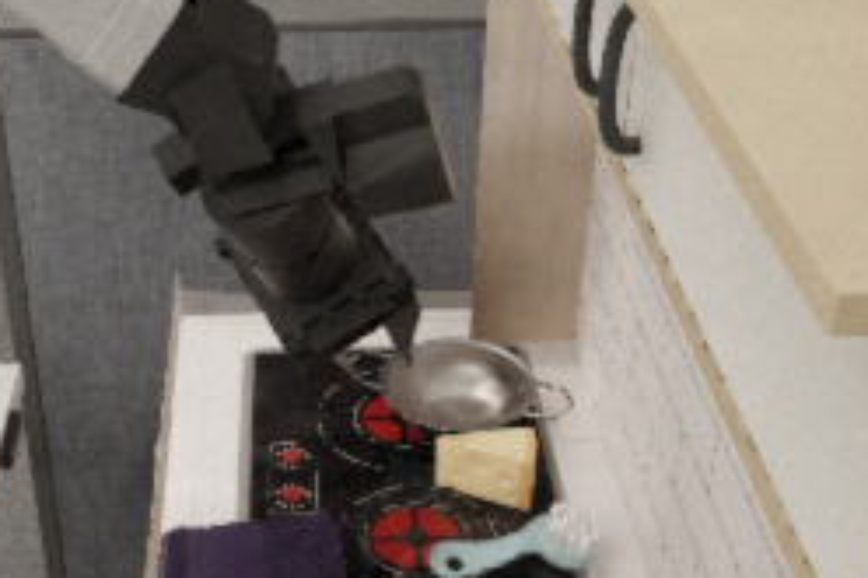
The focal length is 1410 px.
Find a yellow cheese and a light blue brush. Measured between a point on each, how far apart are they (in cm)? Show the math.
Yellow cheese: at (498, 464), depth ≈ 81.8 cm
Light blue brush: at (572, 537), depth ≈ 76.7 cm
Gap across the image ≈ 4.7 cm
Depth gap = 81.8 − 76.7 = 5.1 cm
Total distance = √(gap across the image² + depth gap²) = √(4.7² + 5.1²) = 6.9 cm
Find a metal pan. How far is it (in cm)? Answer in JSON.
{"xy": [439, 397], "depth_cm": 91.9}
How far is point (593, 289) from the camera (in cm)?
92.1
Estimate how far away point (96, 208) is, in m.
1.063
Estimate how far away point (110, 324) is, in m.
1.118
